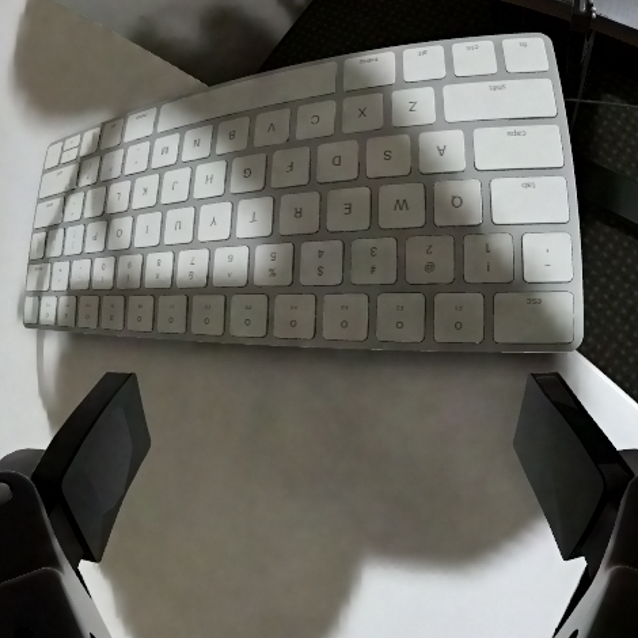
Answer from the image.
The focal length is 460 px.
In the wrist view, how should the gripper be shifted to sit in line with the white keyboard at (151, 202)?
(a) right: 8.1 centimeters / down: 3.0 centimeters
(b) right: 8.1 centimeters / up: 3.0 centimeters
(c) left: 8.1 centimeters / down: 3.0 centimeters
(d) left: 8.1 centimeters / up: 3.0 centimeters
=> (d) left: 8.1 centimeters / up: 3.0 centimeters
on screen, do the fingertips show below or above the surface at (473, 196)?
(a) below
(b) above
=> (a) below
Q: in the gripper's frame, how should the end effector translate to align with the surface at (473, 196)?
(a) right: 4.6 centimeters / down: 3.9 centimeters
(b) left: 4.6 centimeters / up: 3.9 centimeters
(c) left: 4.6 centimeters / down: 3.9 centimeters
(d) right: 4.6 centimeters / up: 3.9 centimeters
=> (d) right: 4.6 centimeters / up: 3.9 centimeters
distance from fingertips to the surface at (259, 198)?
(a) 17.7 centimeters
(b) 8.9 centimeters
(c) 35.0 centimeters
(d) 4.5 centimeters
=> (b) 8.9 centimeters
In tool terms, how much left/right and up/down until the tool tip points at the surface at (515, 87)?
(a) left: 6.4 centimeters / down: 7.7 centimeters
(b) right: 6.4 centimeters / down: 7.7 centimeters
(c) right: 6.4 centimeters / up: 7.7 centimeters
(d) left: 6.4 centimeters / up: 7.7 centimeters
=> (c) right: 6.4 centimeters / up: 7.7 centimeters
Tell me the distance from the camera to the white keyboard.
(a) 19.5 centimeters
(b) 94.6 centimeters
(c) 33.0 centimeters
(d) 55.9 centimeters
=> (a) 19.5 centimeters
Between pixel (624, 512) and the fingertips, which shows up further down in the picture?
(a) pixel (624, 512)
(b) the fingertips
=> (a) pixel (624, 512)
